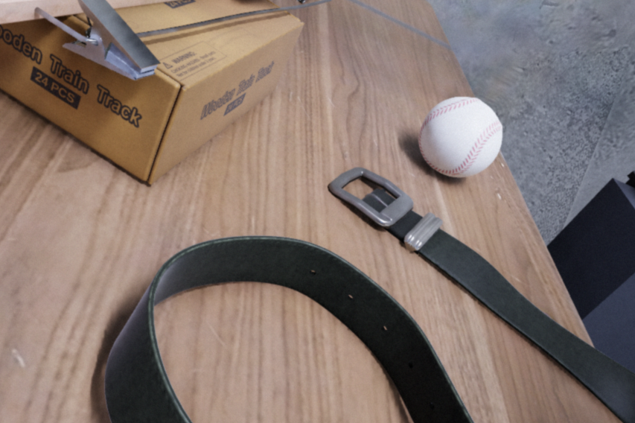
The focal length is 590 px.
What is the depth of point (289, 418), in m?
0.272
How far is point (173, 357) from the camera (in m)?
0.269
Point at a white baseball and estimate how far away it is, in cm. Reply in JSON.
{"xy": [455, 128], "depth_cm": 49.6}
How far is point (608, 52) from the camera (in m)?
1.124
